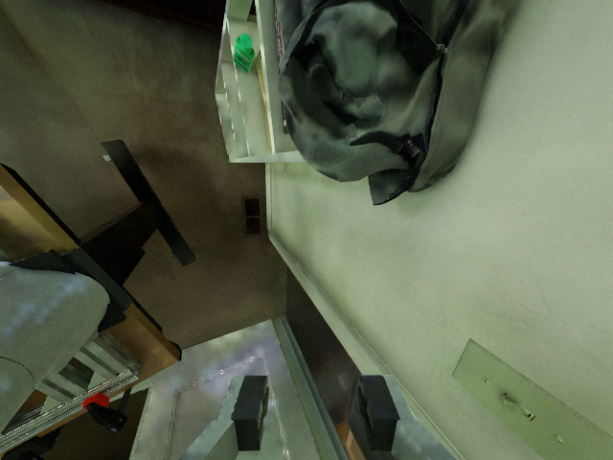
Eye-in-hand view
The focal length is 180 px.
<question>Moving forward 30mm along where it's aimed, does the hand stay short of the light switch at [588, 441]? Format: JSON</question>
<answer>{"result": true}</answer>
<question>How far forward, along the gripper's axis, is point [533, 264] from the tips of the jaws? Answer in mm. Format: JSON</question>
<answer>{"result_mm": 117}</answer>
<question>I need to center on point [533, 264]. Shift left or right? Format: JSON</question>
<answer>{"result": "right"}</answer>
